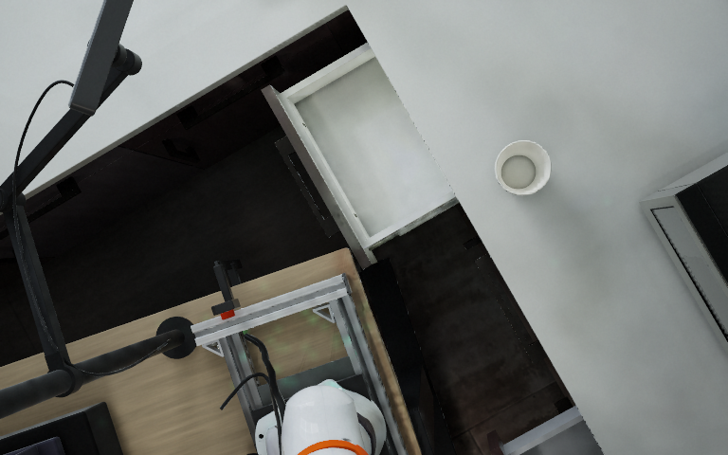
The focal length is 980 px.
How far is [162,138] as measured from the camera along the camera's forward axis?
6.531 ft

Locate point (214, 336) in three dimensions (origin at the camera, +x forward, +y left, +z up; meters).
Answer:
(1.722, 0.262, -0.192)

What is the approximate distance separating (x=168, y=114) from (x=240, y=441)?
60.1 centimetres

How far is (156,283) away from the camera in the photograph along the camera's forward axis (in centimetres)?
263.0

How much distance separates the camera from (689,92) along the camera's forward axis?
167.0cm

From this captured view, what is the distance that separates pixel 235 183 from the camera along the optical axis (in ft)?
8.58

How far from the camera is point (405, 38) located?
5.618 ft

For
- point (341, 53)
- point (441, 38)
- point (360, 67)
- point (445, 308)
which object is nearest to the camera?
point (441, 38)

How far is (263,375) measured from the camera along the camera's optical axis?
5.142 ft

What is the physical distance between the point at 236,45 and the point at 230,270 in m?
0.40

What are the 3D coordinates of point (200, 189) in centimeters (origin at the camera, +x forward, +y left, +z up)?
(262.2, 43.6, 10.2)

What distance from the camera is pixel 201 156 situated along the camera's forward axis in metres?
2.36

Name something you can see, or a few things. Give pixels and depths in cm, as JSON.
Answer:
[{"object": "paper cup", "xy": [515, 172], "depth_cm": 167.6}]

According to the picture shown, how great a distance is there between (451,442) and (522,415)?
23.1 cm

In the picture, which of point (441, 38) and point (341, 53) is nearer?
point (441, 38)

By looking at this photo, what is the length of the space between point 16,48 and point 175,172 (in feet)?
2.15

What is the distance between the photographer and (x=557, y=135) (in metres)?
1.69

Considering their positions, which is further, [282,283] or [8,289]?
[8,289]
